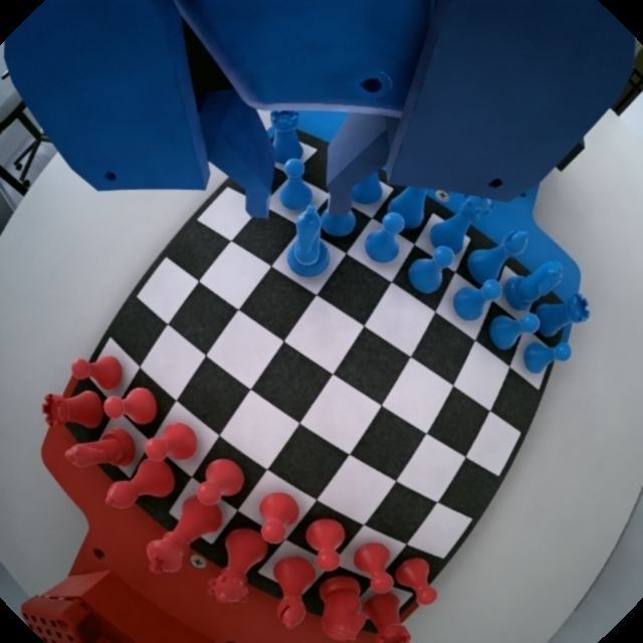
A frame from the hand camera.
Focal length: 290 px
Getting the fingertips onto the blue pawn near (537, 351) requires moving 10.7 centimetres to the right, 3.9 centimetres down and 3.4 centimetres forward.
In the wrist camera image, pointing straight at the blue rook near (550, 324) requires the gripper to move down.
From the current fingertip position, the surface at (30, 439) is reached by moving 16.7 centimetres to the left, 9.7 centimetres down and 5.3 centimetres forward.
To bring the tool in line with the red pawn near (136, 405), nudge it left.
The lateral and vertical move bringing the gripper in line with the red knight near (338, 616) is 1.9 centimetres to the right and 13.4 centimetres down.
